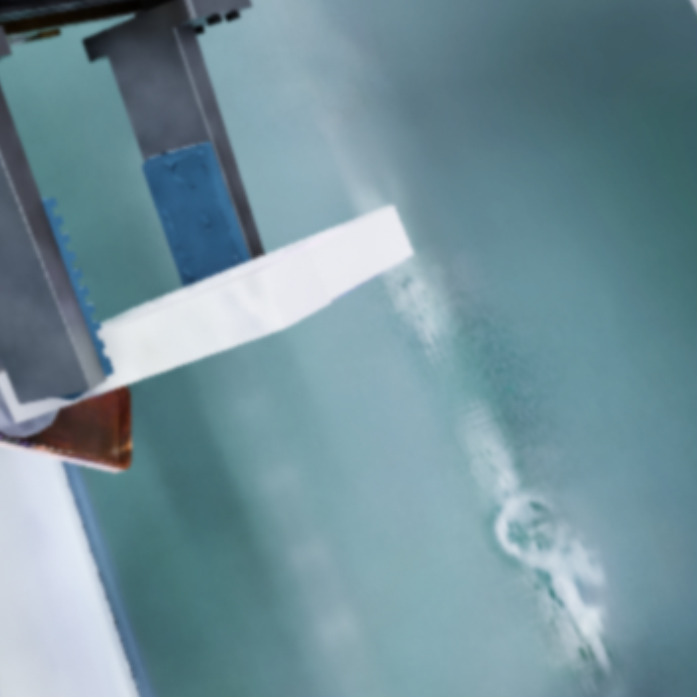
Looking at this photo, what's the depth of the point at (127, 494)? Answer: approximately 46.5 centimeters
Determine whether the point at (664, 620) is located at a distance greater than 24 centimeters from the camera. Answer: yes
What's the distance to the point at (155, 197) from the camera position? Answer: approximately 35.0 centimeters
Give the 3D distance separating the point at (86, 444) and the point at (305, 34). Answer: approximately 24.6 centimeters
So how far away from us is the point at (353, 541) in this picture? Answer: approximately 46.3 centimeters
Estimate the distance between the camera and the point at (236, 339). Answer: approximately 27.5 centimeters
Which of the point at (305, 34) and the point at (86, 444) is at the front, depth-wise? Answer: the point at (86, 444)
